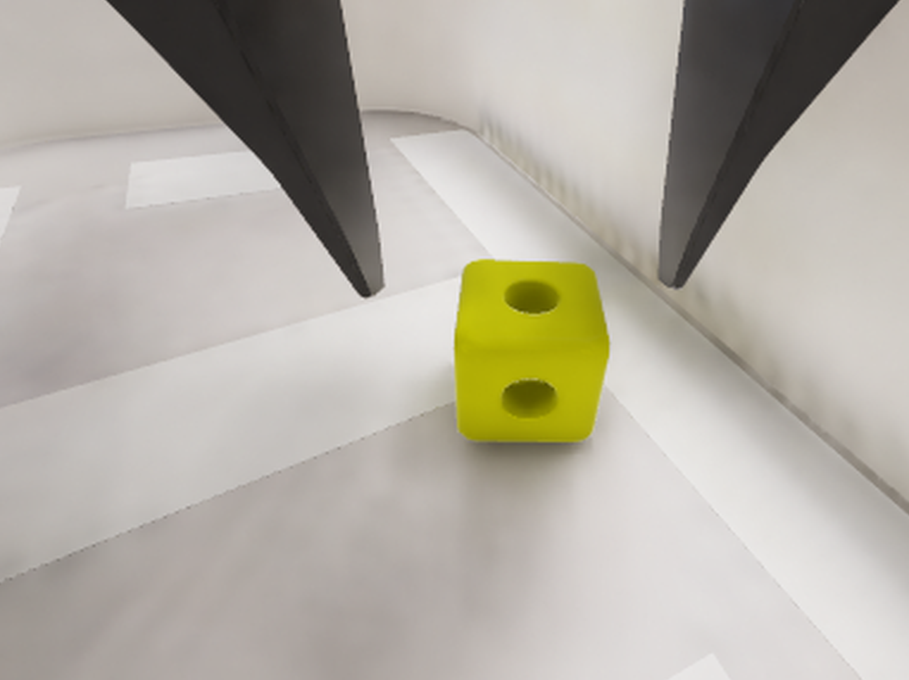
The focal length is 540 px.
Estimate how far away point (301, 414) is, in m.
0.132
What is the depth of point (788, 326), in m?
0.142
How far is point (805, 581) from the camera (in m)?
0.108
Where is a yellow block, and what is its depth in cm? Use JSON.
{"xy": [515, 319], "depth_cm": 11.3}
